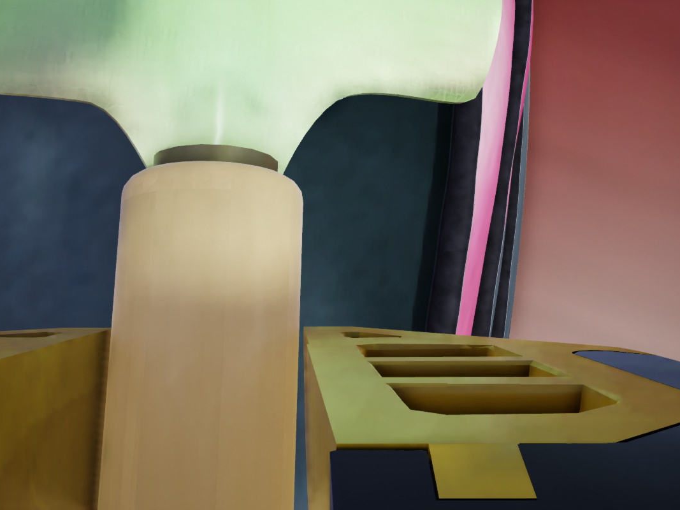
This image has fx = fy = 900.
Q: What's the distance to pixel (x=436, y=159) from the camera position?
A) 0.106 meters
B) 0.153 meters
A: B
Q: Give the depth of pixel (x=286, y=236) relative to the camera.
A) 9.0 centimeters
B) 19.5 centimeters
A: A
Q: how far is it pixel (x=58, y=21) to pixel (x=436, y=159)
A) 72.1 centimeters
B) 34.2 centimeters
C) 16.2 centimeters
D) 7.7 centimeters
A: D
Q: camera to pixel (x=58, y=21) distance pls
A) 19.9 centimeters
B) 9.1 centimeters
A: B
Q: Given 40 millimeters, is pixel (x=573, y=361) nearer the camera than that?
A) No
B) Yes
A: A
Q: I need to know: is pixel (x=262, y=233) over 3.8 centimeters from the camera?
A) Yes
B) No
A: A
